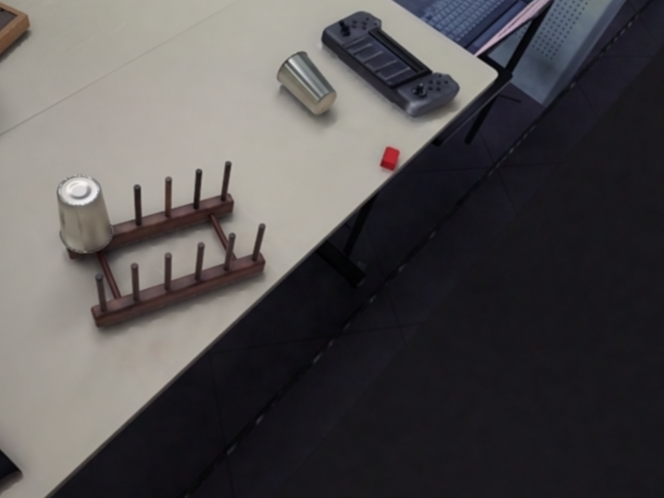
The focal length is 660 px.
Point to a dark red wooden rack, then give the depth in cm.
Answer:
(202, 209), 85.8 cm

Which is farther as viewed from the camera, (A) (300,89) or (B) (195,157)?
(A) (300,89)

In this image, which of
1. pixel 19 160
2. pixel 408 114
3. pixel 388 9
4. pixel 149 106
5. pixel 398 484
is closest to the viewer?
pixel 19 160

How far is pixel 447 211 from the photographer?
2003 millimetres

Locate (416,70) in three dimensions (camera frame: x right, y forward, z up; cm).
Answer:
(13.9, 108.3, 29.1)

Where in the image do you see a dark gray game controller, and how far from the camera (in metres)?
(427, 95), 1.061 metres

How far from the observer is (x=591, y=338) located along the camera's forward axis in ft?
6.13

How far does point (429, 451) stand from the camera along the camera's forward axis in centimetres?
158.8

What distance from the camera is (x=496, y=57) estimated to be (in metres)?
2.37

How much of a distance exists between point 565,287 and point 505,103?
73.5 centimetres

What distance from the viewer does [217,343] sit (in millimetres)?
1618

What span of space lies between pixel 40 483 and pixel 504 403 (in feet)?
4.19

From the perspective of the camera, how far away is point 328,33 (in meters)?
1.09

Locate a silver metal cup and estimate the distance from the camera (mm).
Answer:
[81, 218], 740 mm

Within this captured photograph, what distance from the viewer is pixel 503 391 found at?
171.7 cm

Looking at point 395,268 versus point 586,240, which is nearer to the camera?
point 395,268

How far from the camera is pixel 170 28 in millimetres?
1059

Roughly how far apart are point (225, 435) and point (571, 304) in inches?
41.66

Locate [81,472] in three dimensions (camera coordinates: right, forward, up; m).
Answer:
(-0.531, 1.397, -0.473)

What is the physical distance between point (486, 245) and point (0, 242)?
1.45 meters
